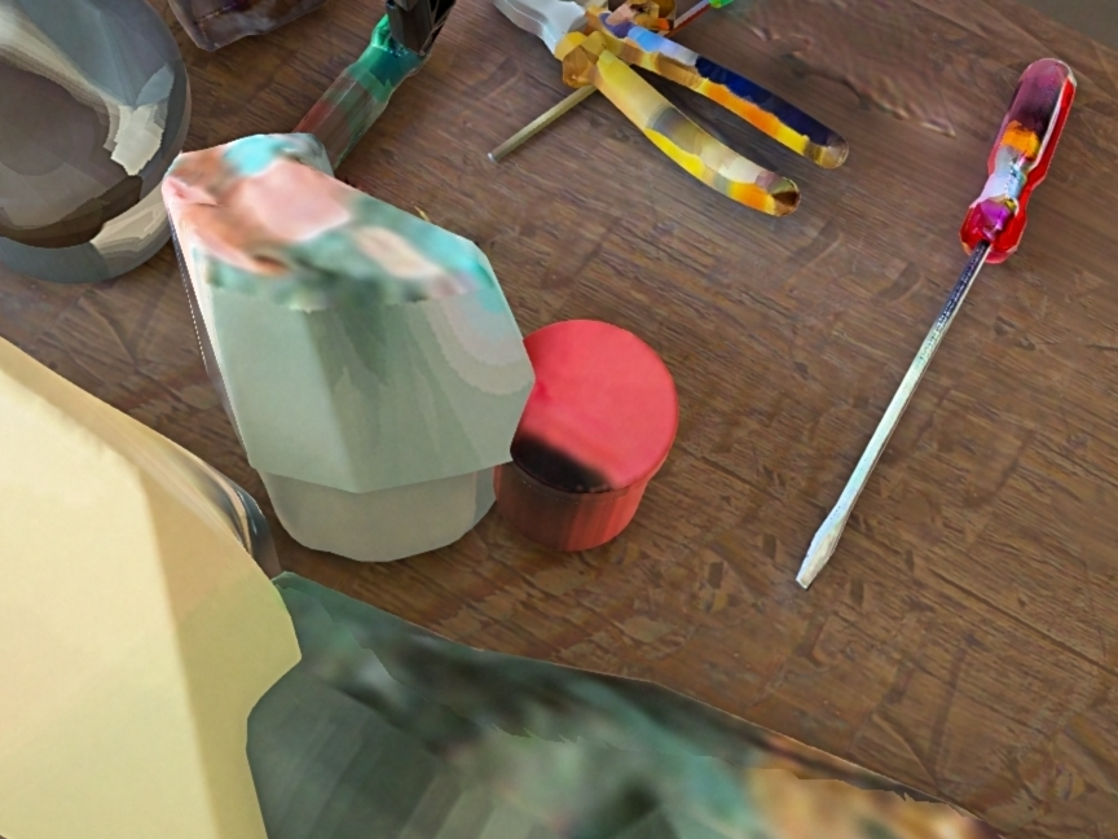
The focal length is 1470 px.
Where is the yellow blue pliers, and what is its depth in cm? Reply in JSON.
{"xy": [597, 27], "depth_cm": 64.1}
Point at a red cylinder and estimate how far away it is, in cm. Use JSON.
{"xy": [568, 451], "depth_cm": 50.9}
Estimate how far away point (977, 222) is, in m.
0.627
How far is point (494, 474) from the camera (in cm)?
57.2
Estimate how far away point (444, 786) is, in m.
0.425
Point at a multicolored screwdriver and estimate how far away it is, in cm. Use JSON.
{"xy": [1009, 193], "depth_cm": 63.2}
